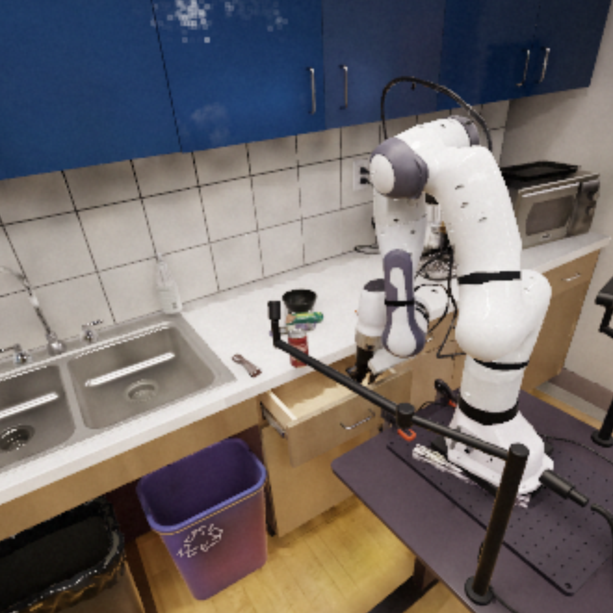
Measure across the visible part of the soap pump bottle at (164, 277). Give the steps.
Physical size: about 22.7 cm
Edges: (158, 250), (173, 313)
Apparent size = sqrt((173 - 158)^2 + (313 - 250)^2) = 65 px
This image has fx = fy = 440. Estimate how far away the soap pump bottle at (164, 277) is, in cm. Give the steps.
Depth = focal length * physical size / apparent size = 440 * 22.7 / 65 = 153.7 cm
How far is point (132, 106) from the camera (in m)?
0.991
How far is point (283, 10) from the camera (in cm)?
106.5
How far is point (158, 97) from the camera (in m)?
1.010
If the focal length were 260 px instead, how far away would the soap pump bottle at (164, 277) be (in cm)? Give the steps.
Depth = focal length * physical size / apparent size = 260 * 22.7 / 65 = 90.8 cm
